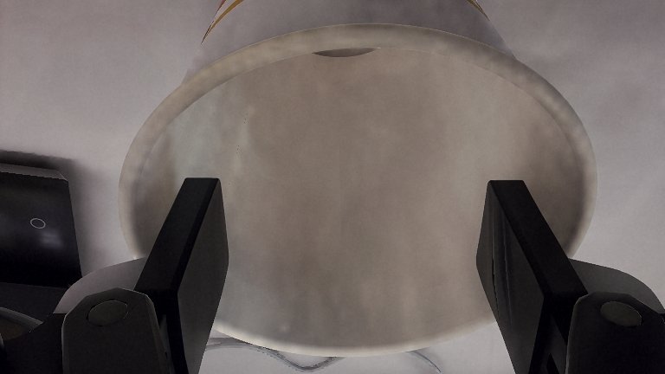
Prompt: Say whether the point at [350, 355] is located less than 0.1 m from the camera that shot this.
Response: nope

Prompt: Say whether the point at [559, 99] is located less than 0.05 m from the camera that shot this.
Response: nope

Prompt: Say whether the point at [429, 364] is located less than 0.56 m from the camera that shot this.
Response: yep

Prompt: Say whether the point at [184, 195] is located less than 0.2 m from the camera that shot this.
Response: yep

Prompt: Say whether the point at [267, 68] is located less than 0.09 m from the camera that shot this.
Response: nope

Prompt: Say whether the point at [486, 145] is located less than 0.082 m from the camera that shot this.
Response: nope

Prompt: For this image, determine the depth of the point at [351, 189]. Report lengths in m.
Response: 0.177 m

